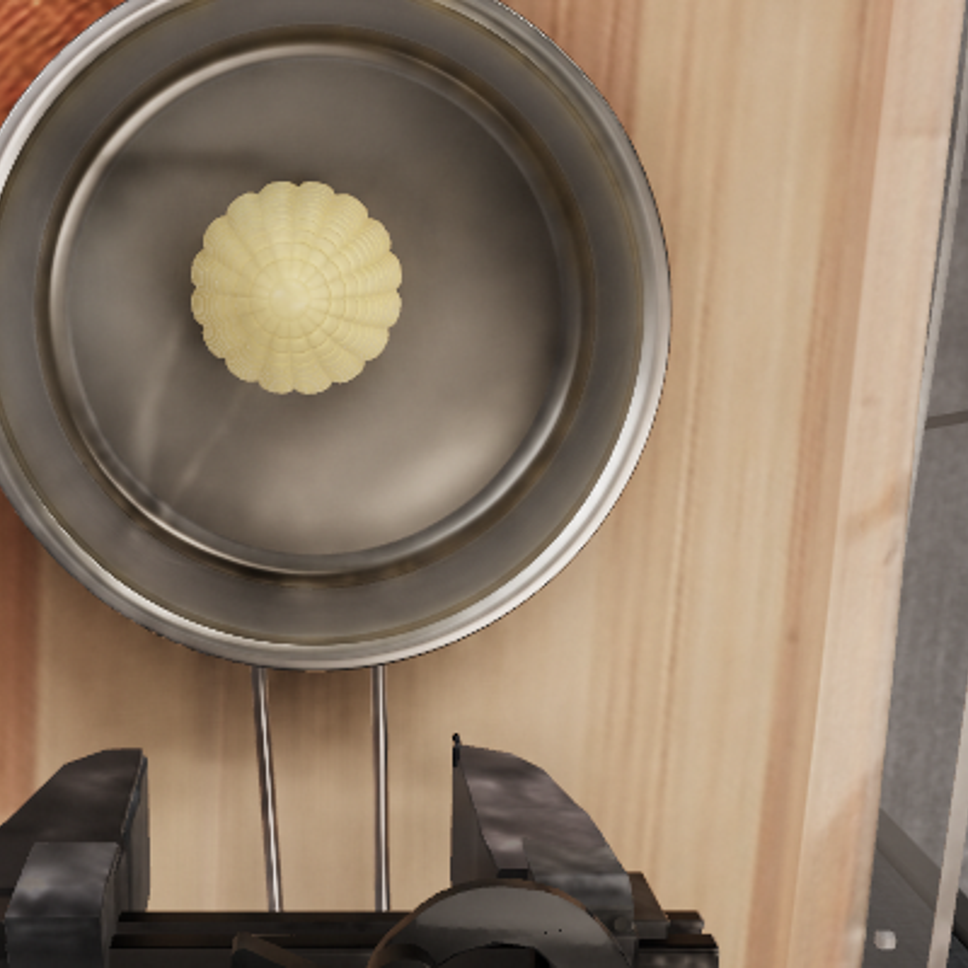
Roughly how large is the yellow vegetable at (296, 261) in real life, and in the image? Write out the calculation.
Physical span ≈ 3.0 cm
Edges: (296, 186), (296, 389)
Apparent span = 389 - 186 = 203 px
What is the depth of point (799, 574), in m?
0.225
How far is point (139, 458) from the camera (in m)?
0.221
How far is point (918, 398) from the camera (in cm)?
22.0
